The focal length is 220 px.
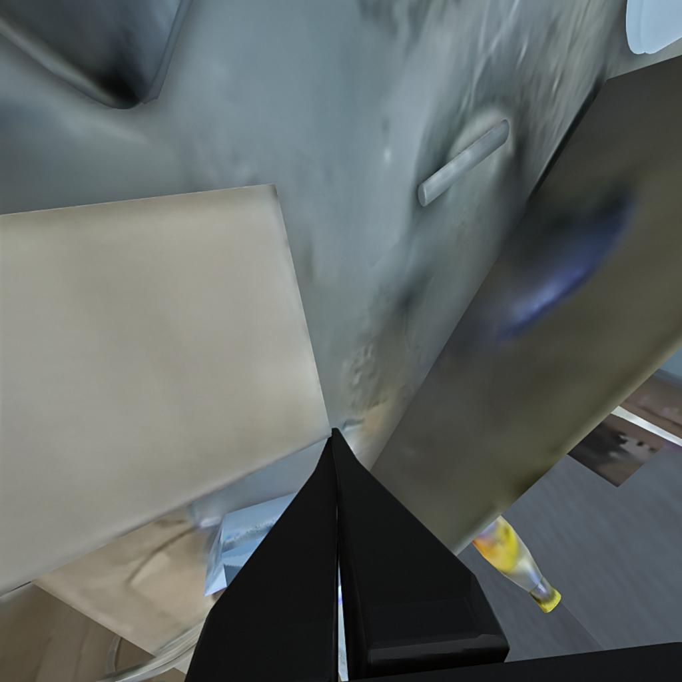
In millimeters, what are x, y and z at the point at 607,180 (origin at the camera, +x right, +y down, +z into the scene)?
(161, -97, 130)

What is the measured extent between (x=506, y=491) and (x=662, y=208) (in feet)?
0.60

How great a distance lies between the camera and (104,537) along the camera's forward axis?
0.07 m

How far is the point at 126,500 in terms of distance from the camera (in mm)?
67

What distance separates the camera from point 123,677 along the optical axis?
196mm

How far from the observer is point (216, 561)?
14.0 cm

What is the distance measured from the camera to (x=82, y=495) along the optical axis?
6.0 centimetres

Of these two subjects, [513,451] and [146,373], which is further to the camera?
[513,451]

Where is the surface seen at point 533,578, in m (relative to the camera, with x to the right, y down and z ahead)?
(0.261, 0.322, 0.292)

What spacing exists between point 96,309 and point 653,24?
11.47 inches

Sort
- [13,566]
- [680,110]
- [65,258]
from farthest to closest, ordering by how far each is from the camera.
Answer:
[680,110], [13,566], [65,258]

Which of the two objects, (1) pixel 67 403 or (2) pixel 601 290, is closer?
(1) pixel 67 403

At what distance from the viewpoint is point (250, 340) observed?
2.34 inches

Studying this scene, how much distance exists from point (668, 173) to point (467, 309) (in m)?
0.11

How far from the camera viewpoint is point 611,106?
0.14 m

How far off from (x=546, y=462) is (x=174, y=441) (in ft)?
0.63

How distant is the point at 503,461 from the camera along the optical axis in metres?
0.15
